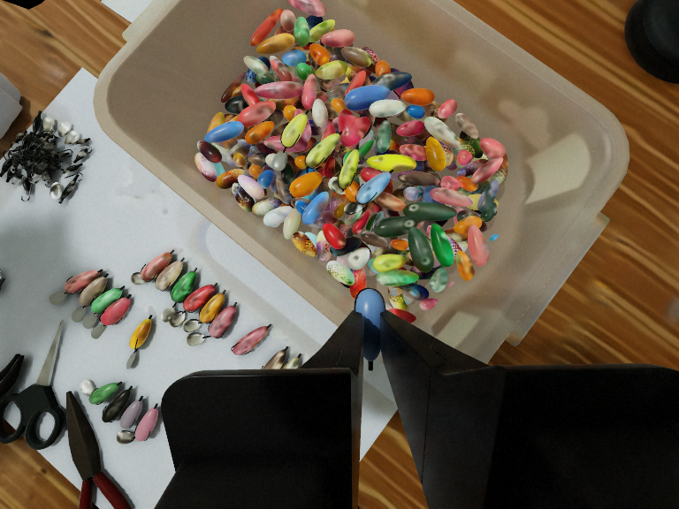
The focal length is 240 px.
Q: In the actual world, point x=395, y=434 is how far from the red handled needle nose pliers seen at x=87, y=470 in millimetres? Format: JSON
A: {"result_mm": 286}
Q: How far back from the lens is the red handled needle nose pliers seen at x=87, y=470 in millimetres? Format: JSON
A: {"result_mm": 217}
Q: Check whether point x=370, y=169 lies at a greater depth than point x=186, y=199. Format: JSON
A: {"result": true}
Q: Length of the straight line joining point x=495, y=137 and point x=439, y=284 in millimetres? Format: JSON
A: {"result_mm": 137}
